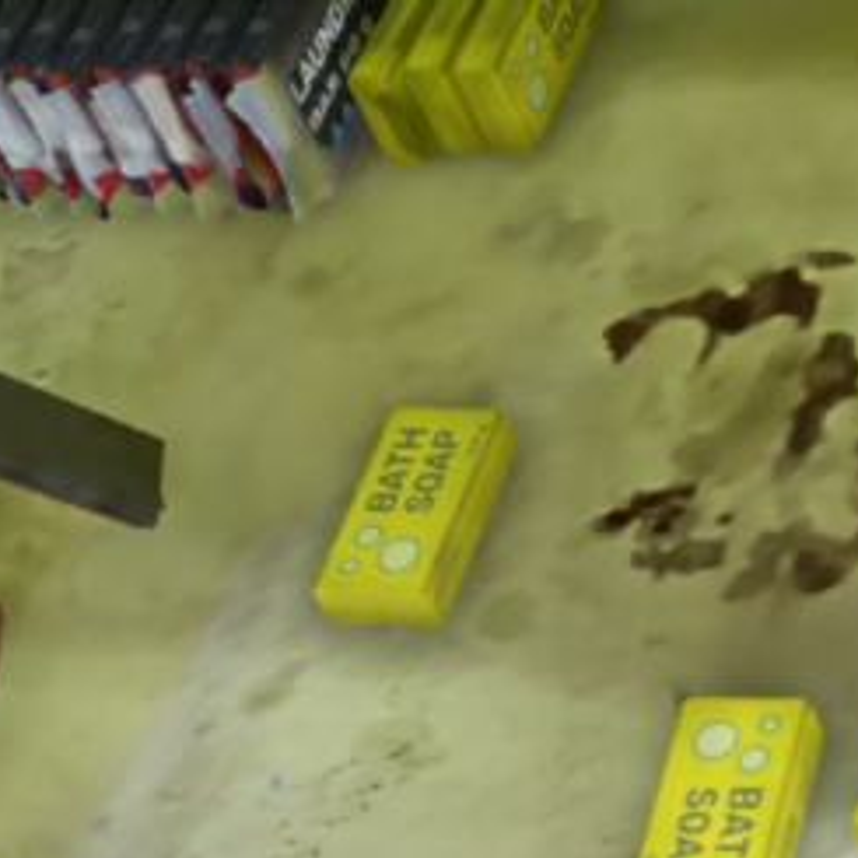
From the image, the width of the yellow soap box @ column 390, row 555 is estimated at 1.5 inches.
